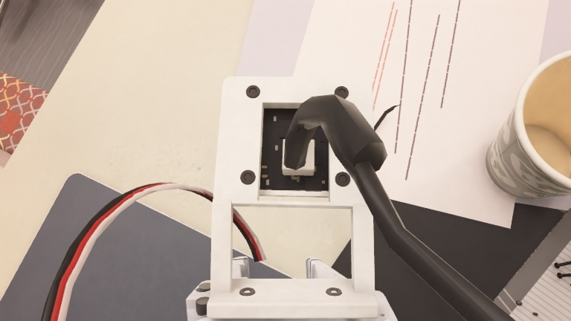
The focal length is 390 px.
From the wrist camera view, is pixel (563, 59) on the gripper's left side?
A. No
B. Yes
A
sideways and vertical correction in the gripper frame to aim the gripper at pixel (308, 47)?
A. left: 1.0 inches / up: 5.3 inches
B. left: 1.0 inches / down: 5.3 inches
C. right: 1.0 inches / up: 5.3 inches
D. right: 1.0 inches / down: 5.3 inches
C
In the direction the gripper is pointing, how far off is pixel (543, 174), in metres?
0.015 metres
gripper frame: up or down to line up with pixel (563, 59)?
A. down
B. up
B
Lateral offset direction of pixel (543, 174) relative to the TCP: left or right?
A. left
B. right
B
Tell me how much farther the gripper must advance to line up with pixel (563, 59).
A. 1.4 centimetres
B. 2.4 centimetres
B
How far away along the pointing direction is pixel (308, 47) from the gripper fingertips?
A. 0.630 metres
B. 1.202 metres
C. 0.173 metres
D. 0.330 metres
C
